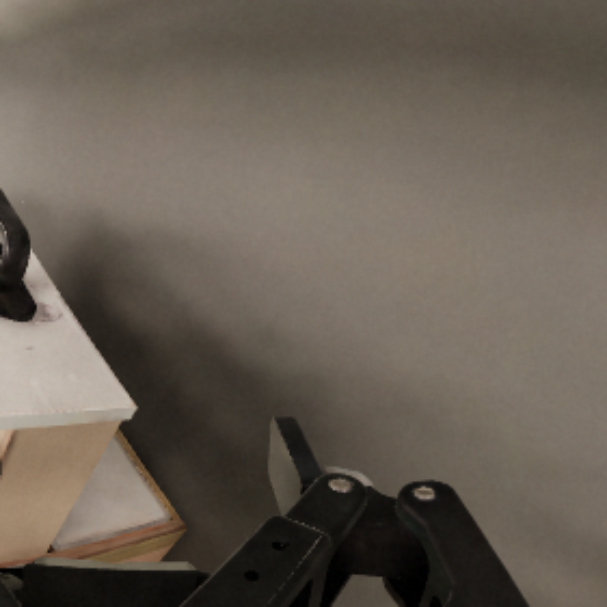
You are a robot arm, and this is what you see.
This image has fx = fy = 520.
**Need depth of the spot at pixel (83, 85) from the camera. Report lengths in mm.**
477 millimeters

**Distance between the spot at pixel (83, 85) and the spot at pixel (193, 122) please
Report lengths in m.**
0.19 meters

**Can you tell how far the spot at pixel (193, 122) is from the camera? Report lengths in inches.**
15 inches

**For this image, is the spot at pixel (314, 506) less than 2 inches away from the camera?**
no

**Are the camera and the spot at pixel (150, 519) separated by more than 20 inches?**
no

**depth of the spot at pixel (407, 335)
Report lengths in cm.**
28 centimeters

